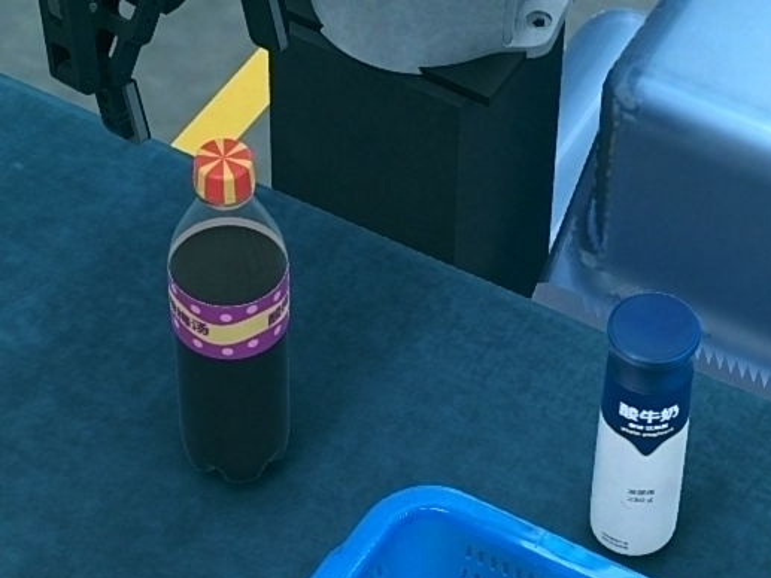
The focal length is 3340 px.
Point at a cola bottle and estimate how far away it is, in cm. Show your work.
Pixel: (248, 300)
Opposite edges: (174, 336), (287, 336)
Size in pixels = 287 - 174 = 113 px
Actual size ≈ 6.0 cm
Distance from the camera = focal length × actual size / size in pixels = 3340 × 6.0 / 113 = 177.3 cm
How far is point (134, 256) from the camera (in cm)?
197.3
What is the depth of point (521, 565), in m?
1.73
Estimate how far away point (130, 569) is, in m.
1.83
